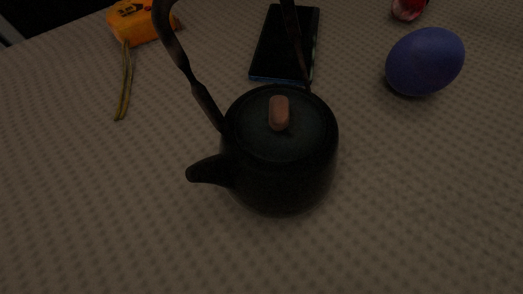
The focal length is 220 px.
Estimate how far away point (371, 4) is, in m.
0.335
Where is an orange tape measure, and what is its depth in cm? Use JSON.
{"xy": [124, 26], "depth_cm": 27.3}
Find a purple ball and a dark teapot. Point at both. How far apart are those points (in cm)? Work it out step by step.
Purple ball: at (419, 74), depth ≈ 20.0 cm
Dark teapot: at (267, 188), depth ≈ 13.9 cm
Difference in the image plane ≈ 16.8 cm
Depth difference = 20.0 − 13.9 = 6.1 cm
Total distance = √(difference in the image plane² + depth difference²) = √(16.8² + 6.1²) = 17.9 cm
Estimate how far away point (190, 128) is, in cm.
22.6
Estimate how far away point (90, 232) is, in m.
0.177
